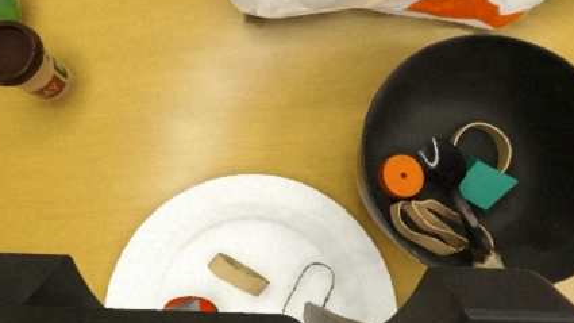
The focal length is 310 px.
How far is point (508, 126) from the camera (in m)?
0.252
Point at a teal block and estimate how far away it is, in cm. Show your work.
Location: (481, 184)
Endpoints: (475, 204), (493, 169)
Span in the image = sqrt((493 - 475)**2 + (204 - 169)**2) = 39 px
Real span ~ 3.0 cm
Depth = focal length * real span / span in the image = 310 * 3.0 / 39 = 23.8 cm
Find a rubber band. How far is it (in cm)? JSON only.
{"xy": [434, 243], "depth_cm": 22.7}
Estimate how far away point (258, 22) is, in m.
0.292
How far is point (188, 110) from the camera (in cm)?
28.0
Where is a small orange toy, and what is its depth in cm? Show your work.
Location: (407, 184)
Endpoints: (381, 187), (419, 167)
Span in the image = sqrt((419 - 381)**2 + (187 - 167)**2) = 43 px
Real span ~ 3.6 cm
Depth = focal length * real span / span in the image = 310 * 3.6 / 43 = 26.0 cm
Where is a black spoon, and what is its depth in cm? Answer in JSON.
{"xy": [434, 157], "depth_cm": 25.9}
